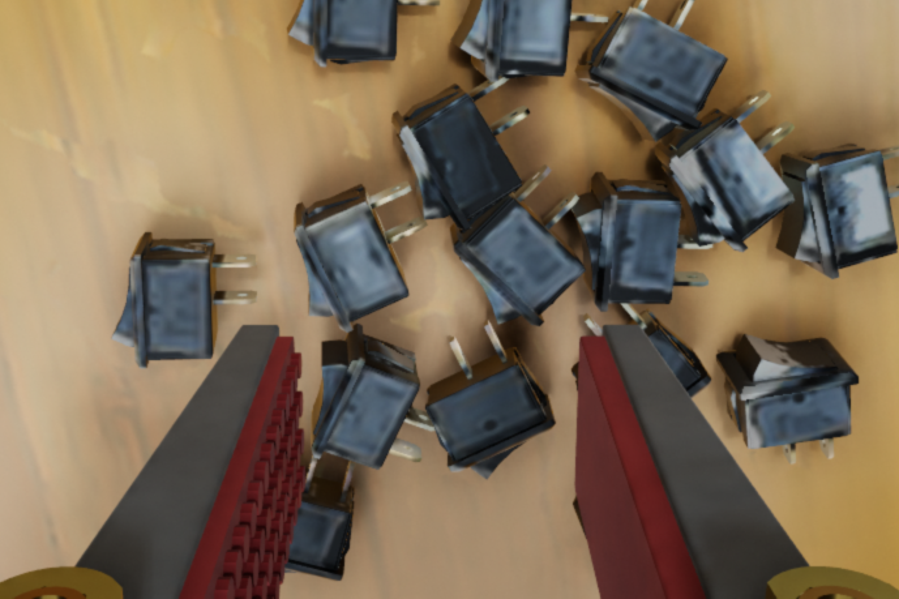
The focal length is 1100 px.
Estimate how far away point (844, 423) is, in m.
0.196
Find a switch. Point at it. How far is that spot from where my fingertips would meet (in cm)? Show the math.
Where the fingertips would meet: at (440, 418), depth ~ 13.7 cm
Switch: at (668, 65), depth ~ 17.9 cm
Forward = object depth - fingertip depth = 17.9 - 13.7 = 4.2 cm
Right of the fingertips ~ 3.7 cm
Down from the fingertips ~ -4.9 cm
Total distance = sqrt(forward**2 + right**2 + down**2) = sqrt(4.2**2 + 3.7**2 + (-4.9)**2) = 7.4 cm
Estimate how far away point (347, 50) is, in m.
0.179
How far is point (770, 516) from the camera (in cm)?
9.4
